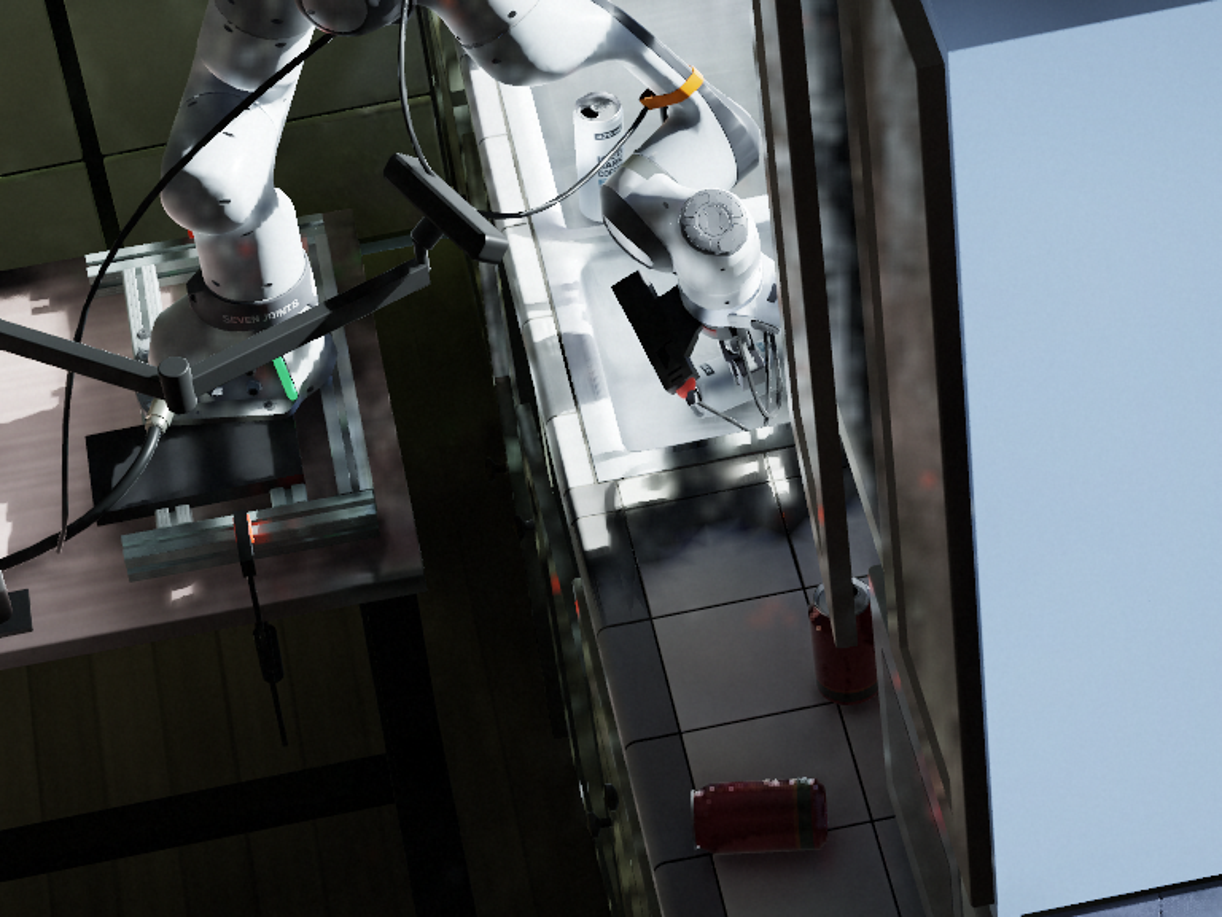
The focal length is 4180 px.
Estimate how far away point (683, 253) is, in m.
4.178
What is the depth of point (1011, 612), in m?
3.034
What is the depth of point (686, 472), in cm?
420.8
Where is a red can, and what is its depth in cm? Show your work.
Location: (743, 809)
Opposite edges: (690, 819), (827, 812)
Size in pixels = sqrt((827 - 690)^2 + (819 - 812)^2) = 137 px
Physical size ≈ 12.4 cm
Depth = focal length * physical size / size in pixels = 4180 * 12.4 / 137 = 378.3 cm
